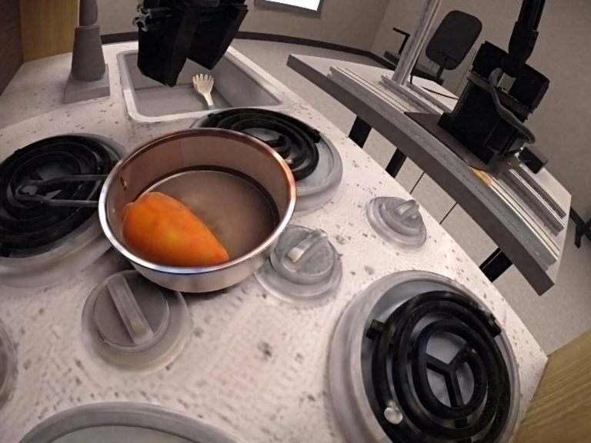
is the tap spout at [87, 14] more distant from the lens than the stove knob at [130, 321]
Yes
If you stretched a string from the point at [215, 395] straight to the tap spout at [87, 14], how long would it be? Measure in mm. Number only.
350
Camera distance of the metal pot at [201, 177]? Measure in mm. Number only.
174
Quick one: depth of the point at [106, 253]? Measure in mm. Number only.
133
The metal pot at [201, 177] is how far from the stove knob at [130, 321]? Measure in mm. Number only.
103
